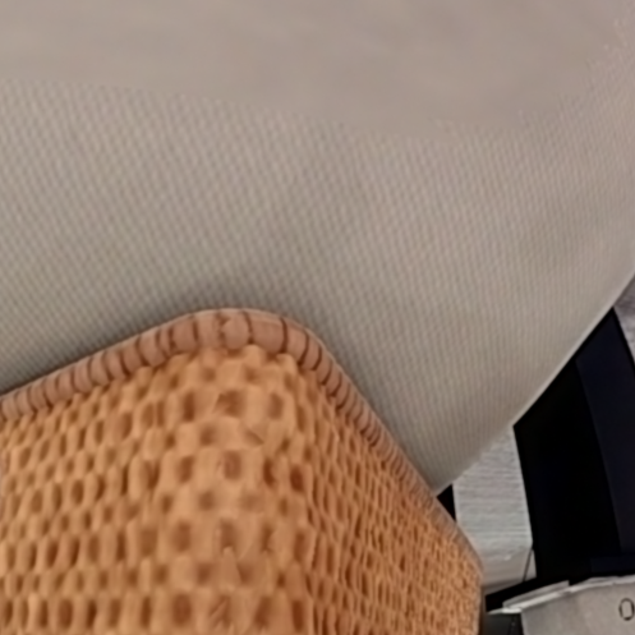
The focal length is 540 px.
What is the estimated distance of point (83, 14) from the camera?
0.422 ft

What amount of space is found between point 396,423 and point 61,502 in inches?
4.86

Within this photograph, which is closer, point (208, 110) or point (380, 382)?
point (208, 110)

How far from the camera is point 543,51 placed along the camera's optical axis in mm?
168

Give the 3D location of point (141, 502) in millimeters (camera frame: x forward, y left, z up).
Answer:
(113, 39, -42)

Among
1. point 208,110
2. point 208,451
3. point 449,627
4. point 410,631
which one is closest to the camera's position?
point 208,451

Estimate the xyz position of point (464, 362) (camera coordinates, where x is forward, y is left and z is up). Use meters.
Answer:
(0.195, -0.055, -0.015)

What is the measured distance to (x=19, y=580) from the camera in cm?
11.5

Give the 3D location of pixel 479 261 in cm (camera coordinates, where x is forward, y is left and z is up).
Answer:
(17.7, -5.5, 1.9)

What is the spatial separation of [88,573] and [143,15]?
150mm

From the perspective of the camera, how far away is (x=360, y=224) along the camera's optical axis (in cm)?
16.1

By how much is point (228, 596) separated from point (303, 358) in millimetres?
64

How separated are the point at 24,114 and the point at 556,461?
0.652 m

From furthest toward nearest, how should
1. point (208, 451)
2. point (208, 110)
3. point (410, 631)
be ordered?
point (410, 631) → point (208, 110) → point (208, 451)

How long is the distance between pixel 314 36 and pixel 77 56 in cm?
6.9

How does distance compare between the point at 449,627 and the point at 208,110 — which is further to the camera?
the point at 449,627

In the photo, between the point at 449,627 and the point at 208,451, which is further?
the point at 449,627

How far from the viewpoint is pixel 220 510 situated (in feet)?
0.358

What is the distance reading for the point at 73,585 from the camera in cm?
10.7

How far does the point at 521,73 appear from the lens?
167 millimetres

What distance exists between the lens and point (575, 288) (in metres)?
0.198

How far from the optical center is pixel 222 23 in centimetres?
14.0

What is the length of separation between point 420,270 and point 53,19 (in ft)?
0.441
